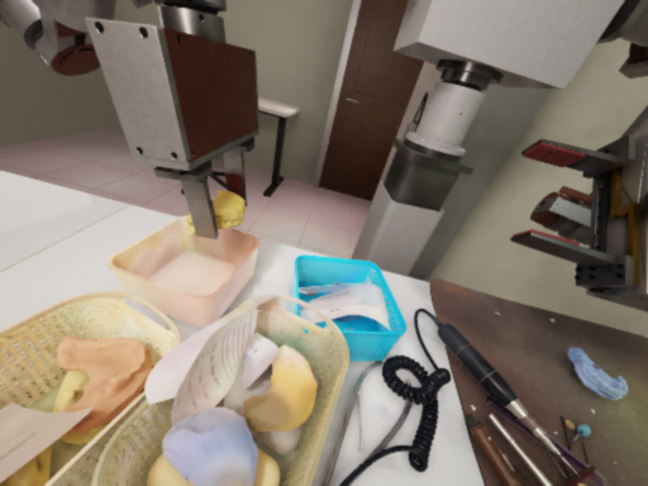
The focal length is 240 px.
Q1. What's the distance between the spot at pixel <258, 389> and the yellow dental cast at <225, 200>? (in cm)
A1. roughly 20.3 cm

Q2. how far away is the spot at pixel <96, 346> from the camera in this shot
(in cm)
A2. roughly 20.1 cm

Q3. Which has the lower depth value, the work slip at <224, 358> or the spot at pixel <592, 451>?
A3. the work slip at <224, 358>

